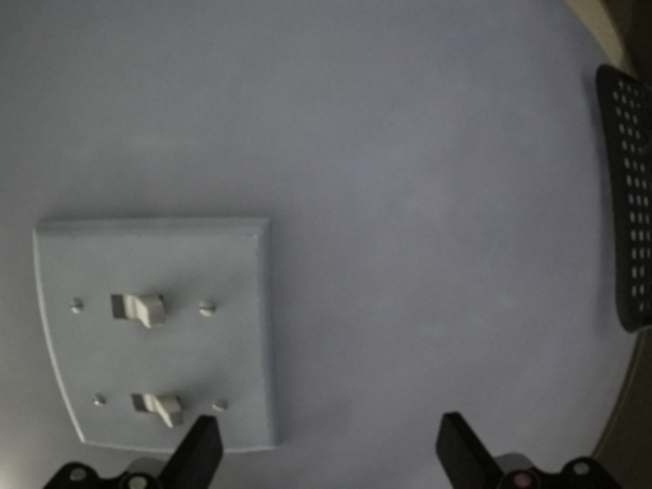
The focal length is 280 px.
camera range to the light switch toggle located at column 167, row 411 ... 87 millimeters
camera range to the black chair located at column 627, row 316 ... 194 millimeters
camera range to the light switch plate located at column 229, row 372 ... 106 millimeters
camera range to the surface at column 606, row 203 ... 243 millimeters
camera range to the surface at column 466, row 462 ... 61 millimeters
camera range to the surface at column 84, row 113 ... 83 millimeters
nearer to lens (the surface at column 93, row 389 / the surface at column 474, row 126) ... the surface at column 93, row 389
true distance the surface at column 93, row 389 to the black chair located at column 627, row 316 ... 486 millimeters
